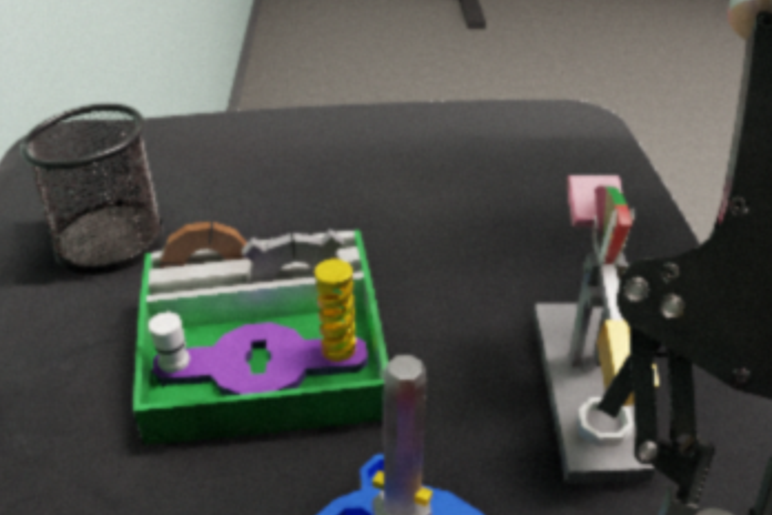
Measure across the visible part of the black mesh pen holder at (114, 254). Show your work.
Physical span: about 8.0 cm
Edge pixels: (42, 207), (148, 172)
Span in pixels = sqrt((148 - 42)^2 + (207 - 172)^2) = 112 px
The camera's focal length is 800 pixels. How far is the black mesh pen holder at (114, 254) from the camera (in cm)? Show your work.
Depth = focal length * physical span / span in pixels = 800 * 8.0 / 112 = 57.1 cm
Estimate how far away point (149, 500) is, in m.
0.41
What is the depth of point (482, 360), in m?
0.47
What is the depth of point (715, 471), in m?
0.39
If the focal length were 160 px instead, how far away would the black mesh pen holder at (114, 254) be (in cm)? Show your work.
Depth = focal length * physical span / span in pixels = 160 * 8.0 / 112 = 11.4 cm
